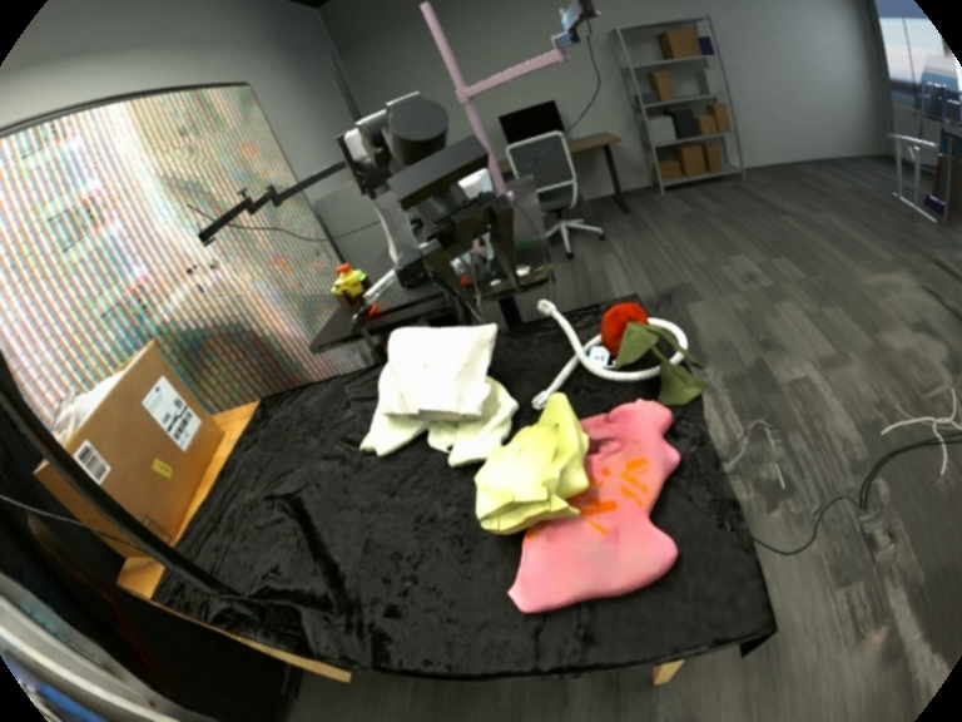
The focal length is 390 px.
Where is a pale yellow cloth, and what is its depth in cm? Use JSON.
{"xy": [531, 476], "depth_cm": 35.8}
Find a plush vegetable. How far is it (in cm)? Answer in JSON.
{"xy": [618, 334], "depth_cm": 52.0}
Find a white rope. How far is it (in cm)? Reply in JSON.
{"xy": [545, 395], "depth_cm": 54.5}
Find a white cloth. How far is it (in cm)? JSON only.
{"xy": [435, 387], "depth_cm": 53.8}
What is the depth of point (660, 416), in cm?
41.6
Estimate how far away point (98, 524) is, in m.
0.49
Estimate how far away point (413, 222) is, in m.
1.45
